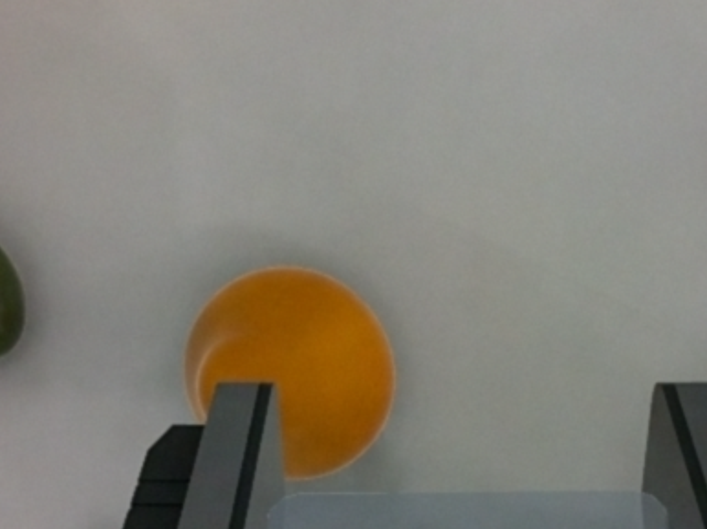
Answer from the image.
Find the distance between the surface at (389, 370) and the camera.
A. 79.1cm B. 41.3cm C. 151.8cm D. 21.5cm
B
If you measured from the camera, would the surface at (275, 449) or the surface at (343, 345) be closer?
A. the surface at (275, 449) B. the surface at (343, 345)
A
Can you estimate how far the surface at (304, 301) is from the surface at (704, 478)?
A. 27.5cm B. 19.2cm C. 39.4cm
A
